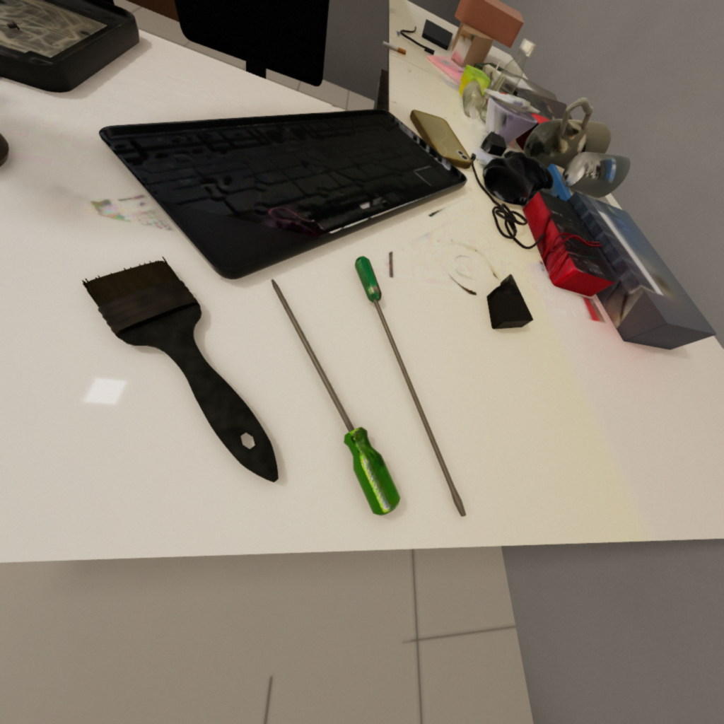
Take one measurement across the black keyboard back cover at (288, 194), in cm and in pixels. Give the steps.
Real span ~ 39.6 cm
Opposite edges: (155, 203), (465, 184)
Apparent span = sqrt((465 - 155)**2 + (203 - 184)**2) = 311 px
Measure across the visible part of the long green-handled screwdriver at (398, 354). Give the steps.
Real span ~ 23.8 cm
Opposite edges: (359, 256), (463, 515)
Apparent span = sqrt((463 - 359)**2 + (515 - 256)**2) = 279 px
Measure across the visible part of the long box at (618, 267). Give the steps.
Real span ~ 28.3 cm
Opposite edges: (568, 199), (677, 347)
Apparent span = sqrt((677 - 568)**2 + (347 - 199)**2) = 184 px
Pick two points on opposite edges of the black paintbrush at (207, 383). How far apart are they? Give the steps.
Real span ~ 18.1 cm
Opposite edges: (120, 271), (277, 474)
Apparent span = sqrt((277 - 120)**2 + (474 - 271)**2) = 257 px
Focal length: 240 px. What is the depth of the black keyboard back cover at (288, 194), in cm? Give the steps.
Distance = focal length * real span / apparent span = 240 * 39.6 / 311 = 30.6 cm
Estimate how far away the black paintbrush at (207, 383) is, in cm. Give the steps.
Distance = focal length * real span / apparent span = 240 * 18.1 / 257 = 16.9 cm
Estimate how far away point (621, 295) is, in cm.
33.9
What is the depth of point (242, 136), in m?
0.282
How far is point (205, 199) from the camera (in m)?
0.226
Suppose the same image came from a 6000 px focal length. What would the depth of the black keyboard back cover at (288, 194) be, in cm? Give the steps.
Distance = focal length * real span / apparent span = 6000 * 39.6 / 311 = 764.0 cm
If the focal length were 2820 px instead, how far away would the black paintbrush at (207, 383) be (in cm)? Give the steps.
Distance = focal length * real span / apparent span = 2820 * 18.1 / 257 = 198.6 cm
